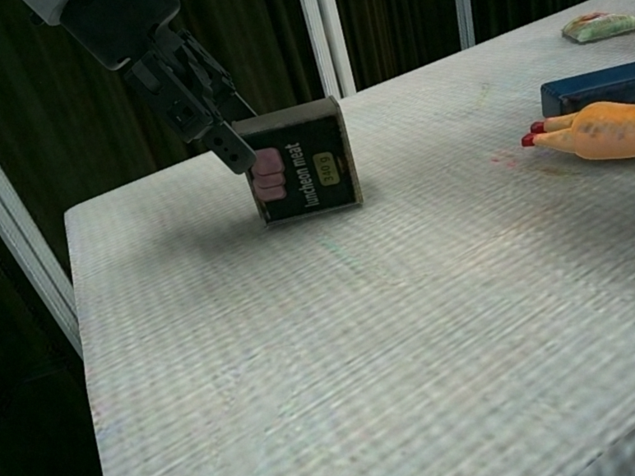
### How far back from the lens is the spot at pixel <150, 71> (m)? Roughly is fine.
0.36

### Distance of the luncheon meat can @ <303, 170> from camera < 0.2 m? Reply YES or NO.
NO.

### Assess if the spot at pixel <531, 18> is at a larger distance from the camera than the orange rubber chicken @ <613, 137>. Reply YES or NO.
YES.

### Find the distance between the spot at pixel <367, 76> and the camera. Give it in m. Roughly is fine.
1.14

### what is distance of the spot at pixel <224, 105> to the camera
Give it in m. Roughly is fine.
0.48

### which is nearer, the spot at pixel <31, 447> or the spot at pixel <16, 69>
spot at pixel <16, 69>

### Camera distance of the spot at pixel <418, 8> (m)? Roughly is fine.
1.23

